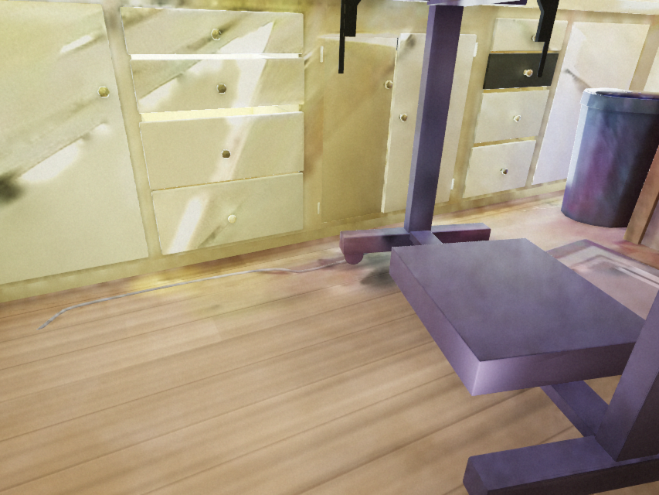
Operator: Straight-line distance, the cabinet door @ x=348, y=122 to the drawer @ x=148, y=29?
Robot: About 0.70 metres apart.
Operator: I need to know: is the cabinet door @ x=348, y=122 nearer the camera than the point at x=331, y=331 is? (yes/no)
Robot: No
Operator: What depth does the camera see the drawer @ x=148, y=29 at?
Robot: Approximately 1.13 metres.
